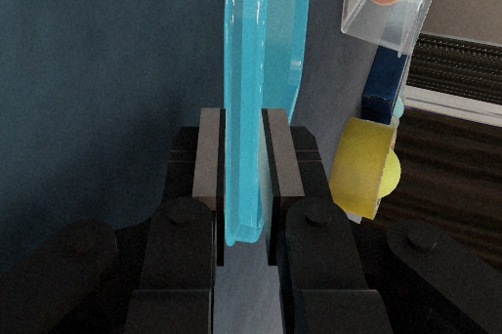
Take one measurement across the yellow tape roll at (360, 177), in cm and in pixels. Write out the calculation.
True size ≈ 9.9 cm
Edge pixels: (349, 211), (372, 122)
Apparent size = √((372 − 349)² + (211 − 122)²) = 92 px
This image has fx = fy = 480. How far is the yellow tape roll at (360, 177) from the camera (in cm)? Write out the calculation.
Depth = focal length × true size / apparent size = 480 × 9.9 / 92 = 51.7 cm
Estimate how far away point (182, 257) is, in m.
0.09
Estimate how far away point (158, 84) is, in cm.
15.7
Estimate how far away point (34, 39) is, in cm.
10.6
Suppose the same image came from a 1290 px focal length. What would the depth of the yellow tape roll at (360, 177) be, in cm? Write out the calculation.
Depth = focal length × true size / apparent size = 1290 × 9.9 / 92 = 138.8 cm
